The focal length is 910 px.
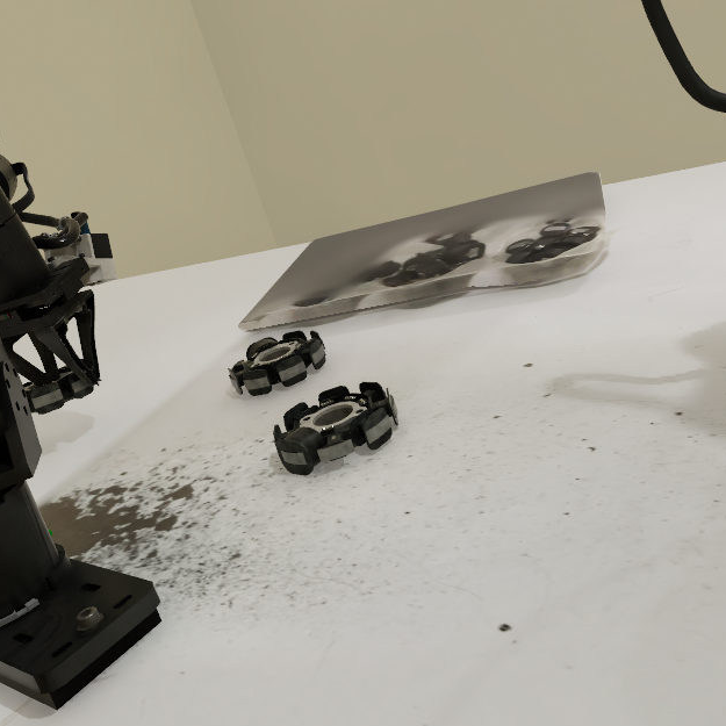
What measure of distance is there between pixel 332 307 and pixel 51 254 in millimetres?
263

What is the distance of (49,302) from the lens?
73.0cm

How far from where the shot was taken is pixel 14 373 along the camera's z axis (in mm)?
544

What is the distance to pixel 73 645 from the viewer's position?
1.540 feet

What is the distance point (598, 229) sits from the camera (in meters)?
0.82

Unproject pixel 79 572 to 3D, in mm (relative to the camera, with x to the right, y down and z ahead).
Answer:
(-156, 112, 539)

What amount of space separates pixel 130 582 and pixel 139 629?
0.02 meters

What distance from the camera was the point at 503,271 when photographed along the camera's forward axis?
807 millimetres

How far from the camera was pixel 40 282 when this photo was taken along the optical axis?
0.75 meters

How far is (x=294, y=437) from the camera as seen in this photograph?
1.991 feet

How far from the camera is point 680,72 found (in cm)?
44.1

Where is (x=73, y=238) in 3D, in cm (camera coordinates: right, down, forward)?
(-24.4, -10.8, 77.9)

